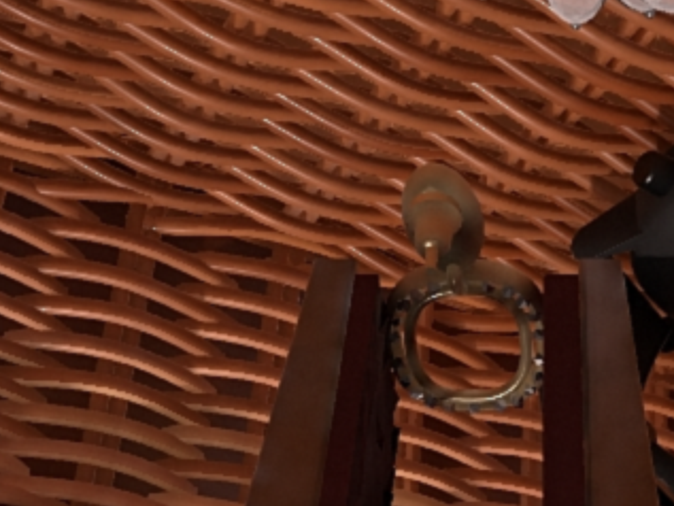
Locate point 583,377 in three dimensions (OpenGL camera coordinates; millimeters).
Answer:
(19, -10, -117)

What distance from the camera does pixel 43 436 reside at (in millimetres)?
217

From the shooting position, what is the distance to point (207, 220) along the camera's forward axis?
222 mm

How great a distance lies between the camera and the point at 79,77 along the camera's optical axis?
0.686ft

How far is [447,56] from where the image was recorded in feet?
0.644

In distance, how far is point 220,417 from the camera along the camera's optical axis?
22.6 cm

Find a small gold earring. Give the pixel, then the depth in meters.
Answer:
[453, 243], 0.123 meters

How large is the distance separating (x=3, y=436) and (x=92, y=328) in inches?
0.74

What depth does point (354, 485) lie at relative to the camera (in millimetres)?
112

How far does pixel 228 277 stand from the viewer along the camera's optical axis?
0.226 m

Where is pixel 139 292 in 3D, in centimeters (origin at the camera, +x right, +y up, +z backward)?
(-2.7, -0.5, -22.0)

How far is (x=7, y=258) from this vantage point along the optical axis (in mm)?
214
